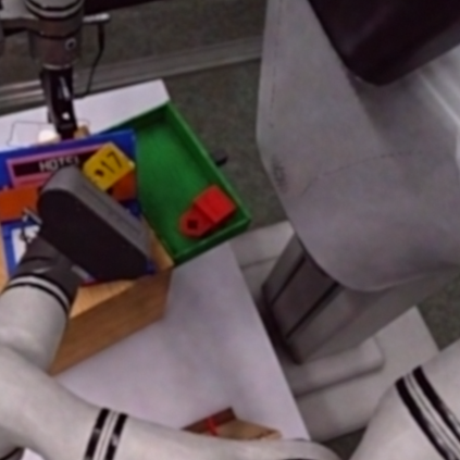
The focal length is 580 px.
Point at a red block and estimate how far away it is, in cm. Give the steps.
Location: (213, 202)
Opposite edges: (182, 233), (227, 197)
Size in the image = sqrt((227 - 182)^2 + (233 - 197)^2) = 58 px
True size: about 7.8 cm
Distance = focal length * true size / size in the image = 580 * 7.8 / 58 = 78.0 cm
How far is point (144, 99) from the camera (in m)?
1.095
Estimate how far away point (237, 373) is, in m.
0.904
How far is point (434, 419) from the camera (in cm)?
30.0
